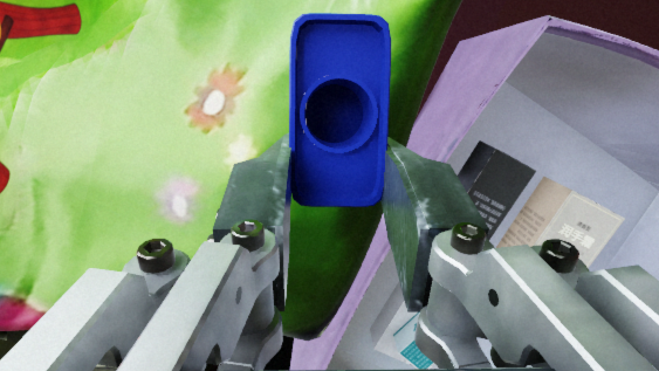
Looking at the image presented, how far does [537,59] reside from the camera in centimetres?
28.1

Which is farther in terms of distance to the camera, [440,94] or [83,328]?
[440,94]

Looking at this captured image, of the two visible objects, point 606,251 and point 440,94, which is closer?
point 440,94

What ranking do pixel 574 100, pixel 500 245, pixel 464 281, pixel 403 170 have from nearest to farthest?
pixel 464 281 < pixel 403 170 < pixel 574 100 < pixel 500 245

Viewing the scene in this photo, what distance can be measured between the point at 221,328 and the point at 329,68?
78 millimetres

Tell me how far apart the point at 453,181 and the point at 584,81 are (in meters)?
0.242

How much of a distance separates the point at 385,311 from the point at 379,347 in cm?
3.0

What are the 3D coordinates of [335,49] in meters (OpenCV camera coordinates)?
(0.001, -0.034, 0.113)

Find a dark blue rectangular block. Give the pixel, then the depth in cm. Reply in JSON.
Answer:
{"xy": [325, 76], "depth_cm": 11.2}

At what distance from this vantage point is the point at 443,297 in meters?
0.074

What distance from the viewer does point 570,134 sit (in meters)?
0.364

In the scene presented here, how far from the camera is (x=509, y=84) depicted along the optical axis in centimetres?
35.2

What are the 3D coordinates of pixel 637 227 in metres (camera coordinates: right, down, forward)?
(0.266, 0.037, 0.387)

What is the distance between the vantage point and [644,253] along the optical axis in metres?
0.372

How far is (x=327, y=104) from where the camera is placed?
0.132 m

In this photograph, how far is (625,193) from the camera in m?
0.381

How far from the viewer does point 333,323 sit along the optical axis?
0.283 metres

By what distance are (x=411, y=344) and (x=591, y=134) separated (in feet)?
0.716
